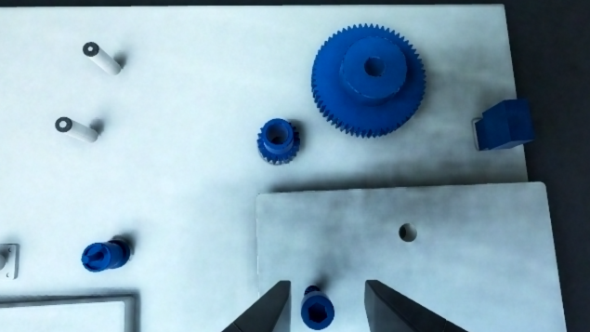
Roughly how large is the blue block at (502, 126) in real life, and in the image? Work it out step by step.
Physical size ≈ 2.4 cm
Opposite edges: (498, 102), (507, 148)
Apparent size = √((507 − 498)² + (148 − 102)²) = 47 px
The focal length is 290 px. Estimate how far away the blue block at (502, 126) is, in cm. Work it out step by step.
Depth = focal length × physical size / apparent size = 290 × 2.4 / 47 = 14.8 cm
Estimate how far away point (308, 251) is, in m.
0.140
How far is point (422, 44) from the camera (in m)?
0.171
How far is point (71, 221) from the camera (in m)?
0.149
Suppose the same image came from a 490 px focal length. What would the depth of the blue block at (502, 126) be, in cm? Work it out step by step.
Depth = focal length × physical size / apparent size = 490 × 2.4 / 47 = 25.0 cm
